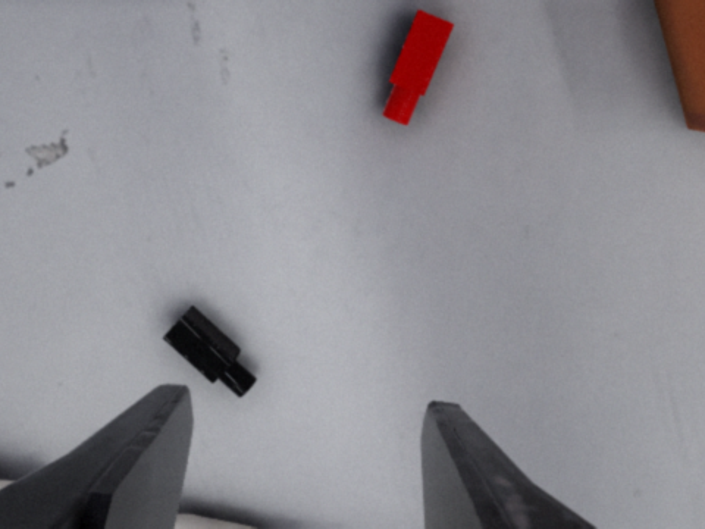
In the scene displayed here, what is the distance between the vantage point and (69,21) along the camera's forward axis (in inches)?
10.92

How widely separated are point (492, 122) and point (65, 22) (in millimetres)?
143

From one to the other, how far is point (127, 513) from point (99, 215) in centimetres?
20.4

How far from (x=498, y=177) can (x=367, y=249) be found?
0.05 meters

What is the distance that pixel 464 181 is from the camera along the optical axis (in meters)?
0.28

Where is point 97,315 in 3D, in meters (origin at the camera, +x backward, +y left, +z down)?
(-0.299, 0.089, 0.018)

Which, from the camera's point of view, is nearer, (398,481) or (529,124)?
(529,124)

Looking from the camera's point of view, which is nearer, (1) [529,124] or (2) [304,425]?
(1) [529,124]

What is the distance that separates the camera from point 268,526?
314mm

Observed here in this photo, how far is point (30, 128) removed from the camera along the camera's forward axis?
286 millimetres

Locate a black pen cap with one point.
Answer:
(201, 351)

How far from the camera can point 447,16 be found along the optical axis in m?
0.27

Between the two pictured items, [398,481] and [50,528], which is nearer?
[50,528]

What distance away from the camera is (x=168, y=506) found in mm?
130

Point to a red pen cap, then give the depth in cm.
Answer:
[403, 96], 26.7 cm

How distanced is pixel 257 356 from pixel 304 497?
0.06 meters

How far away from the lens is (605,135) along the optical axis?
27.8 centimetres

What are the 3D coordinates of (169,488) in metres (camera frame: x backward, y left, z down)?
(-0.130, 0.028, 0.034)

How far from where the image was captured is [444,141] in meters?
0.28
